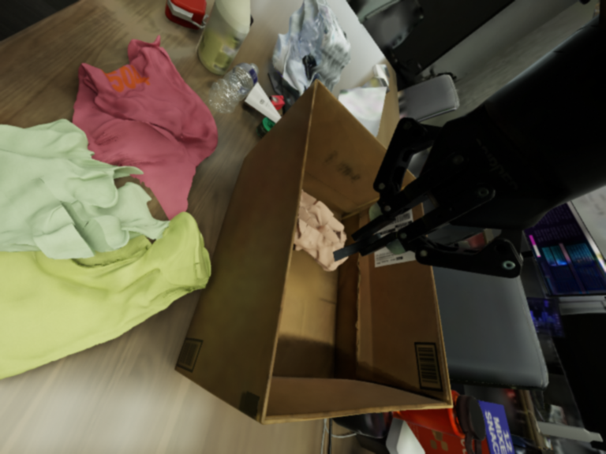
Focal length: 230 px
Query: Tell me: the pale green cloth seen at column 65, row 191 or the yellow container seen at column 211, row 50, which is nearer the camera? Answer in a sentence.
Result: Between the yellow container seen at column 211, row 50 and the pale green cloth seen at column 65, row 191, the nearer to the camera turns out to be the pale green cloth.
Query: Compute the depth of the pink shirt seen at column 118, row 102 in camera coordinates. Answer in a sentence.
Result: From the viewpoint of this photo, the pink shirt seen at column 118, row 102 is 39.7 cm away.
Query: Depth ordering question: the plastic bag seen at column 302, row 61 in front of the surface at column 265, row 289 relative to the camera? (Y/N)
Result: N
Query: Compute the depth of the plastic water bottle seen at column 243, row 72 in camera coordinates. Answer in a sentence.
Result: The plastic water bottle seen at column 243, row 72 sits 57.8 cm from the camera.
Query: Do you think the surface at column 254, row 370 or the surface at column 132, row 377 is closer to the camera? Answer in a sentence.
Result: Between the surface at column 254, row 370 and the surface at column 132, row 377, the one closer to the camera is the surface at column 254, row 370.
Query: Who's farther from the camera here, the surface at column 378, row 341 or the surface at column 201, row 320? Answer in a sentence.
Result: Between the surface at column 201, row 320 and the surface at column 378, row 341, the one that lies farther from the camera is the surface at column 378, row 341.
